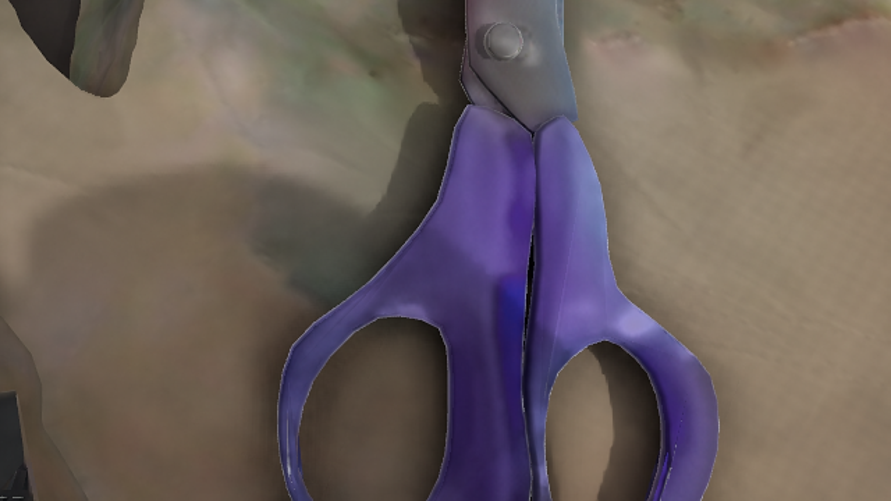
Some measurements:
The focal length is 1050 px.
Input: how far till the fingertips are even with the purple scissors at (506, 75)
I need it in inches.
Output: 1.5in from the fingertips.
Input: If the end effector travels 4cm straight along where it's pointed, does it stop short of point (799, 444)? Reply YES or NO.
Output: NO
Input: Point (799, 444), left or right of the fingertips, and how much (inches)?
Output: Something like 1.7in right.
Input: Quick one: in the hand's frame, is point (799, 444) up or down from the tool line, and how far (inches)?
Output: Shift 0.8in down.
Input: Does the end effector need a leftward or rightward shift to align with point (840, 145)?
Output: right
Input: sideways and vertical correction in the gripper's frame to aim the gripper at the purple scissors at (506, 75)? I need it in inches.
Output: Shift 0.2in right and 1.0in up.
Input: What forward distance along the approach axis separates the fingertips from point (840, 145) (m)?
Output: Approximately 0.039m.
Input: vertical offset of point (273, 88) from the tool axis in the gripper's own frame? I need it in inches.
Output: Shift 0.8in up.
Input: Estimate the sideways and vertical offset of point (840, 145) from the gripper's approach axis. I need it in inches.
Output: Go 1.9in right and 0.6in up.
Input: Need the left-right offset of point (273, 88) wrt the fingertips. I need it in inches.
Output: I'd say 1.0in left.
